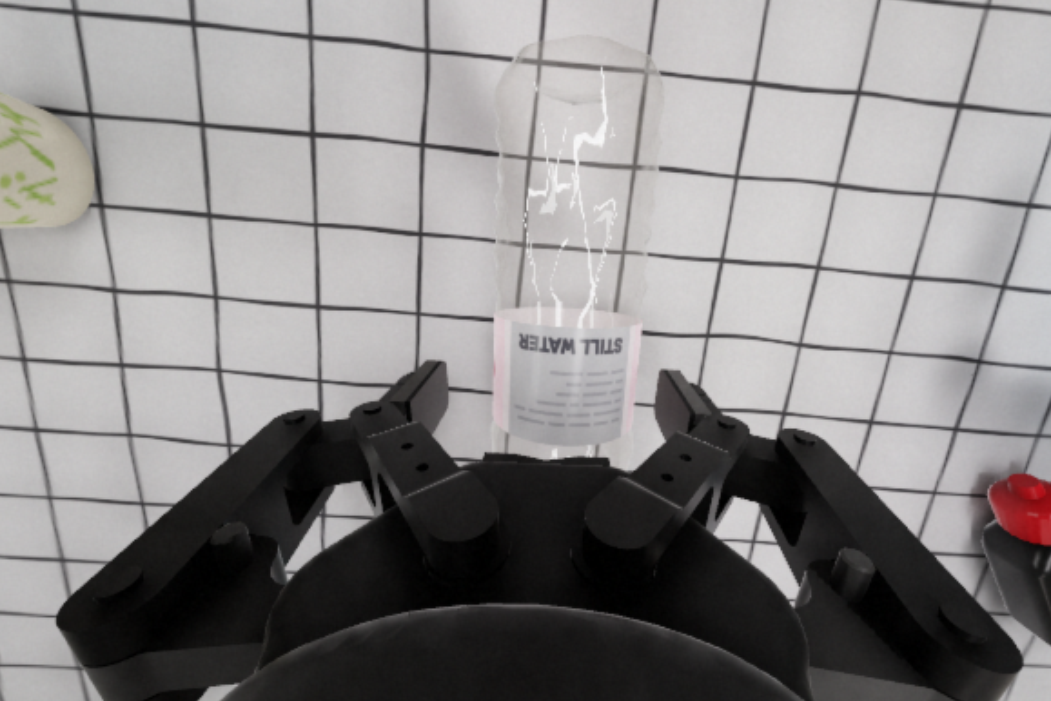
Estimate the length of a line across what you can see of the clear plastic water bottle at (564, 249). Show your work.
Real size ≈ 5.5 cm
Endpoints: (494, 246), (647, 254)
Size in pixels = √((647 − 494)² + (254 − 246)²) = 153 px
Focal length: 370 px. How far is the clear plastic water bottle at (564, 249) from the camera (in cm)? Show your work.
Distance = focal length × real size ÷ size in pixels = 370 × 5.5 ÷ 153 = 13.3 cm
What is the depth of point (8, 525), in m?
0.198
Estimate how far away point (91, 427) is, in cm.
18.8
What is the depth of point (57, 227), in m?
0.168
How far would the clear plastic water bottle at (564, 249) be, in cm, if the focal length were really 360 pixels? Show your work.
Distance = focal length × real size ÷ size in pixels = 360 × 5.5 ÷ 153 = 12.9 cm
